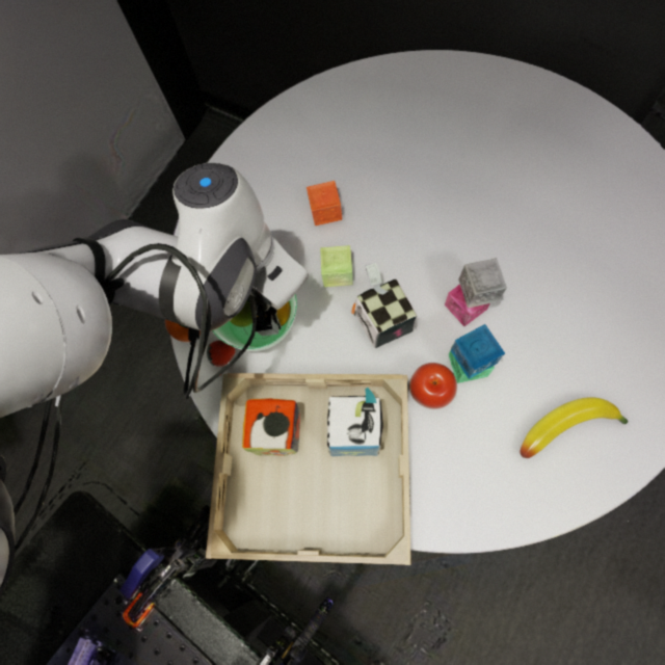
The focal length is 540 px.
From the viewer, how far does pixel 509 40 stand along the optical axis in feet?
3.827

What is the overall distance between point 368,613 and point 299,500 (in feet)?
2.602

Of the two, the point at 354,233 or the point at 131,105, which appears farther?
the point at 131,105

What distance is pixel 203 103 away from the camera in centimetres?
201.6

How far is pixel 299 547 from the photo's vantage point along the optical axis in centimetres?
83.7

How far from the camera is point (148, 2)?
1580 millimetres

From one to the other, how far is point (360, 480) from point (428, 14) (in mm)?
1027

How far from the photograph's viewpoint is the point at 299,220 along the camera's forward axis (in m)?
1.037

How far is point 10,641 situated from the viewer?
778 millimetres

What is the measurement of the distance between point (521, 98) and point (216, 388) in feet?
2.732

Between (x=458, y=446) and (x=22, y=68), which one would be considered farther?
(x=22, y=68)

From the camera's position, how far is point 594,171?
3.372ft

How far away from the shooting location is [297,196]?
1.056m

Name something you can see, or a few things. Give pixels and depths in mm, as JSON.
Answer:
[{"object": "orange cube", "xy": [327, 206], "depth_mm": 981}, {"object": "grey cube", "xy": [478, 276], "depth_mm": 858}, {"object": "square plush toy", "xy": [355, 428], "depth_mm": 811}, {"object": "small light green block", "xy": [340, 273], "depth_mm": 942}, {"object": "yellow banana", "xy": [555, 425], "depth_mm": 839}]

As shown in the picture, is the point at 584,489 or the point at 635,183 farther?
the point at 635,183

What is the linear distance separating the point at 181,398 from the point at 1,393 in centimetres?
140.5

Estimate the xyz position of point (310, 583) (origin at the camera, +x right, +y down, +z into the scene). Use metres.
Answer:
(-0.062, 0.695, 1.497)

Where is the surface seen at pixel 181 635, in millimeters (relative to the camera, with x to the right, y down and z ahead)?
(-211, 422, 753)
